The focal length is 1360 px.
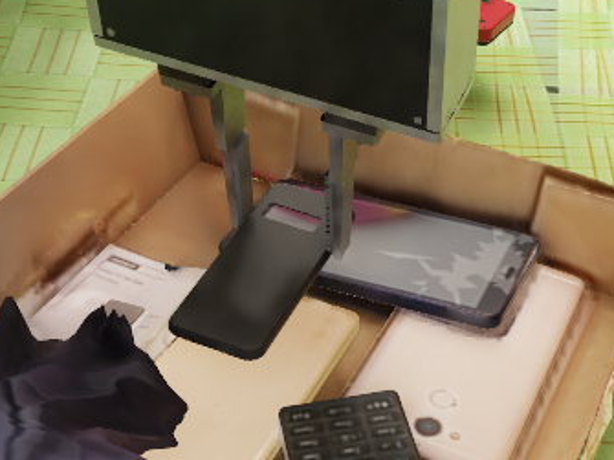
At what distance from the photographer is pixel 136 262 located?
72.4 centimetres

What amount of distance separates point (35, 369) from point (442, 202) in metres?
0.26

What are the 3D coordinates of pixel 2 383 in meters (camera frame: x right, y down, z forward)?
(-0.121, 0.061, 0.566)

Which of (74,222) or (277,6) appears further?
(74,222)

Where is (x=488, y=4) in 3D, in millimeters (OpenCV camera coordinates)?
(116, -144, 856)

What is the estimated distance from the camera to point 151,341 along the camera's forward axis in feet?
2.19

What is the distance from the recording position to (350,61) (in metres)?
0.54

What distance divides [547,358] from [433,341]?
0.06 m

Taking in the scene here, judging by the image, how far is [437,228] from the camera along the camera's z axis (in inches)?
28.83

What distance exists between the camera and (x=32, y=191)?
688mm

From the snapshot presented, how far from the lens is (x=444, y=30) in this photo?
1.654 ft

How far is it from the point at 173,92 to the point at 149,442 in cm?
26.8

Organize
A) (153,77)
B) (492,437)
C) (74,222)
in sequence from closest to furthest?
(492,437) → (74,222) → (153,77)

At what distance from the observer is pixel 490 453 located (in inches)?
24.27

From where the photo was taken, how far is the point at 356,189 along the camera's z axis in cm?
76.7

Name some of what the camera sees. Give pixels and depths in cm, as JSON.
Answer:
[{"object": "dark smartphone", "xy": [444, 275], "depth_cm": 69.8}, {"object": "black back cover", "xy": [244, 272], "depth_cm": 63.8}]

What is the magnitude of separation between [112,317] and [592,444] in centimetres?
23.3
